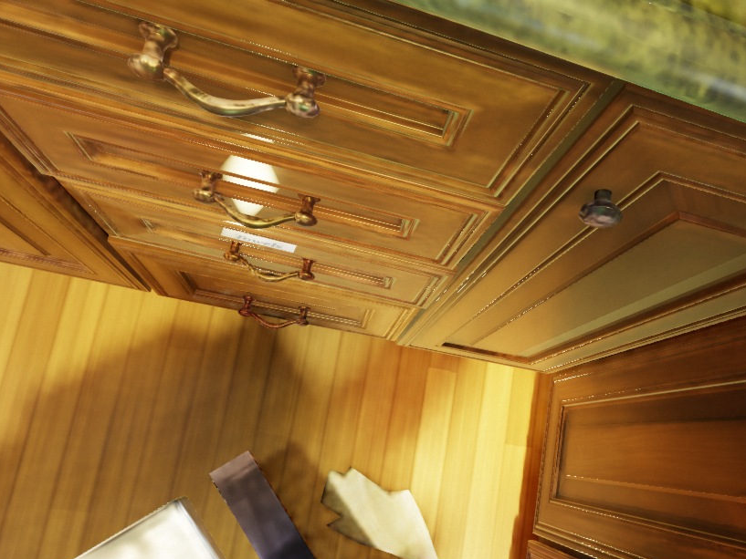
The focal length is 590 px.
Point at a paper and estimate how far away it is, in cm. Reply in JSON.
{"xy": [384, 517], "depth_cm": 105.8}
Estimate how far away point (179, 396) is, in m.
1.006
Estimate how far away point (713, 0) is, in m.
0.236
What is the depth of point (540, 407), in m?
1.168
